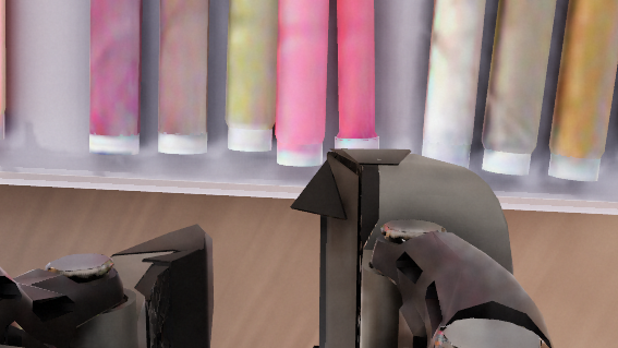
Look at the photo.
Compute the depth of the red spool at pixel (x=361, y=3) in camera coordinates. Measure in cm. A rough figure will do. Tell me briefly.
The red spool at pixel (x=361, y=3) lies at roughly 17 centimetres from the camera.

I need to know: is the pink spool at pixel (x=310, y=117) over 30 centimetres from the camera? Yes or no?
no

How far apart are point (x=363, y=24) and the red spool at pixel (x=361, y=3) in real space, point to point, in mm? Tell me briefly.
The distance separating point (x=363, y=24) and the red spool at pixel (x=361, y=3) is roughly 5 millimetres.

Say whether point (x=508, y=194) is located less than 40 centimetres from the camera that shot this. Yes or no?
yes

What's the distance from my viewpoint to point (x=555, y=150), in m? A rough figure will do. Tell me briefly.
From where the picture was taken, point (x=555, y=150) is about 0.17 metres away.

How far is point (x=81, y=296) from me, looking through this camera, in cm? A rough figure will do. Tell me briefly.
Looking through the camera, point (x=81, y=296) is about 7 centimetres away.

